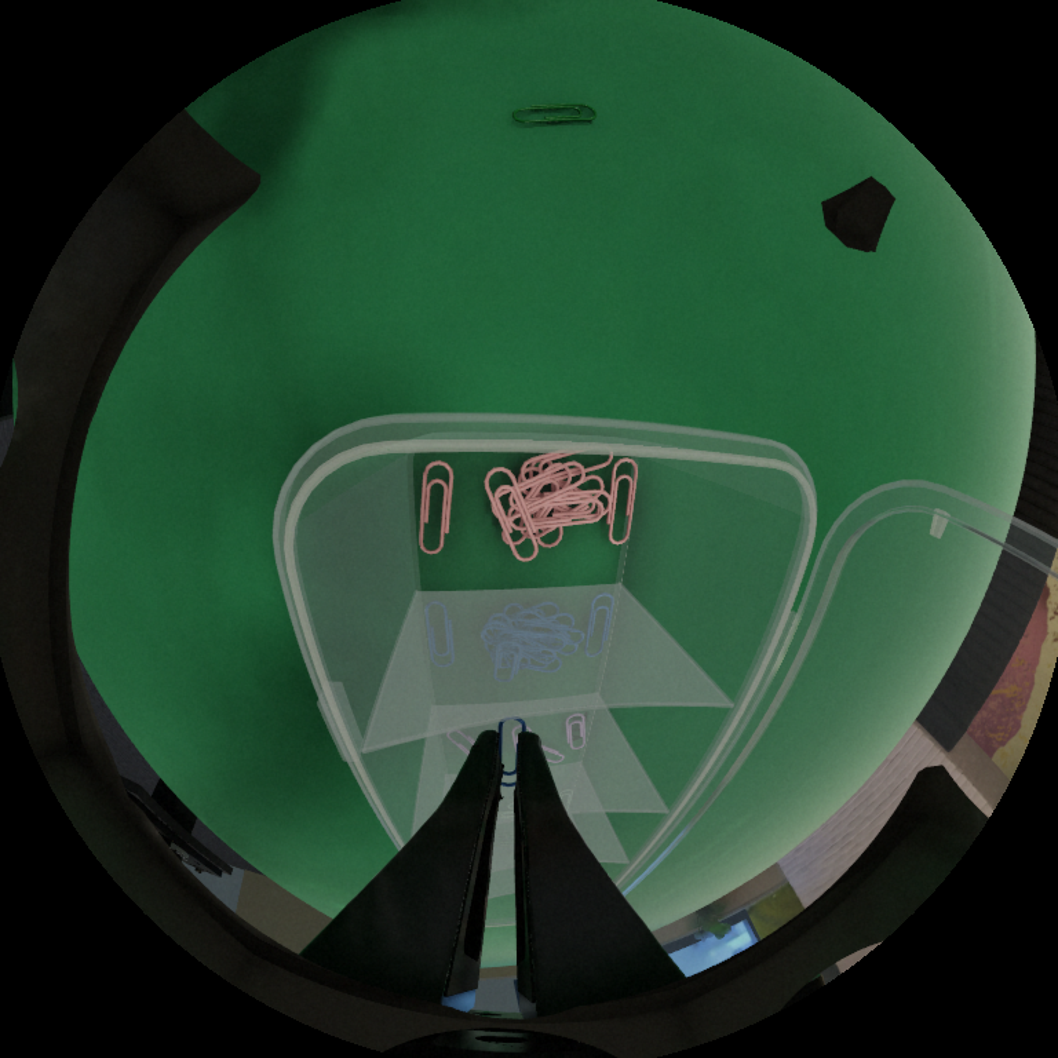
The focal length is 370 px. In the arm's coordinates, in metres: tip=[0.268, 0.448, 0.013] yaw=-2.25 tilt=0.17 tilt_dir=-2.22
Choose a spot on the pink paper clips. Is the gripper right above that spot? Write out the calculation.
Pink paper clips: at (554, 500)
Where the gripper would land: (495, 661)
Offset right in the image ≈ 0.015 m
Offset up in the image ≈ 0.057 m
Image right, in the arm's axes = (cos(yaw), sin(yaw)) = (cos(-2.25), sin(-2.25)) = (-0.628, -0.778)
Image up, in the arm's axes = (-sin(yaw), cos(yaw)) = (0.778, -0.628)
Move = offset right × image right + offset up × image up = 0.015 × (-0.628, -0.778) + 0.057 × (0.778, -0.628) = (0.035, -0.047) m
Target = tip + move = (0.268, 0.448) + (0.035, -0.047) = (0.303, 0.401) m
Length of the move = √(0.035² + (-0.047)²) = 0.059 m
Lined up (within 0.02 m)? 0.059 ≥ 0.02, so no
